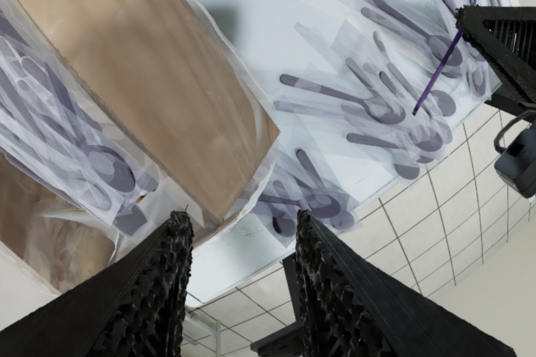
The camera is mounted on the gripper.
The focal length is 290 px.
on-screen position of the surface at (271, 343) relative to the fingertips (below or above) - Below
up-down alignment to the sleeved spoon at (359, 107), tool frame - Down 33 mm
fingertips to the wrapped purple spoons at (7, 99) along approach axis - 118 mm
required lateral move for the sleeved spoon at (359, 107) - Right
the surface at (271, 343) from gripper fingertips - 402 mm
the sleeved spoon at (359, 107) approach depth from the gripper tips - 206 mm
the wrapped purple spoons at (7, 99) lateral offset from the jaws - Left 209 mm
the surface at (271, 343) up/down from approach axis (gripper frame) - Down 383 mm
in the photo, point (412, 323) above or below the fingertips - Below
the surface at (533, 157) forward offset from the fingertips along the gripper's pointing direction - 26 mm
